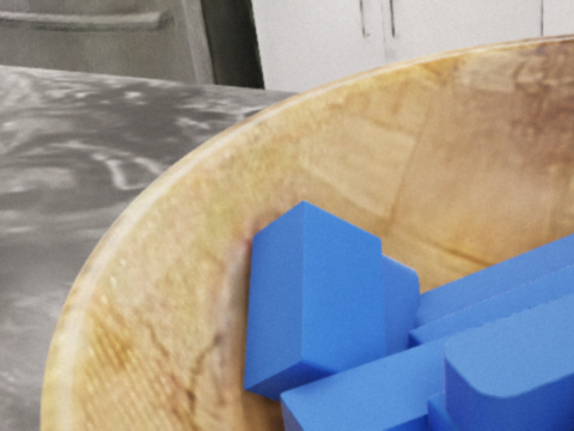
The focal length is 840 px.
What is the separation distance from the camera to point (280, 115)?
346 mm

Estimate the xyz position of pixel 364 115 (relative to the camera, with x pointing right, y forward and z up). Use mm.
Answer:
(33, 365, 43)

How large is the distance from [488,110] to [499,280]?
0.089 metres

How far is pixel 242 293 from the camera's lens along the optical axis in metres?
0.313

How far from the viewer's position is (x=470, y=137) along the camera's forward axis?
14.78 inches

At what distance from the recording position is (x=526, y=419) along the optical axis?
0.219m

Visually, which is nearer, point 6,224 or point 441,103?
point 441,103

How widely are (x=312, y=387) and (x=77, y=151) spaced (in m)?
0.361

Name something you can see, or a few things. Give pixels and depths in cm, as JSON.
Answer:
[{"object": "blue block", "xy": [297, 313], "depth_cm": 27.7}]

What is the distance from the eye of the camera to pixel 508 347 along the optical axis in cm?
22.9

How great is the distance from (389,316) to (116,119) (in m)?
0.374

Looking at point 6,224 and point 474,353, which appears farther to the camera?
point 6,224

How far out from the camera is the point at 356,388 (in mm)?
264

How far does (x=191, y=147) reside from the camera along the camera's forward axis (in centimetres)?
55.8

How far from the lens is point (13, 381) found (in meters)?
0.365

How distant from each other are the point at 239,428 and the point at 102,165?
31.2 cm

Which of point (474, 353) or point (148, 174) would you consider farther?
point (148, 174)

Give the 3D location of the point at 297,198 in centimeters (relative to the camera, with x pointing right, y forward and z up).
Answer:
(0.4, 34.4, 0.7)
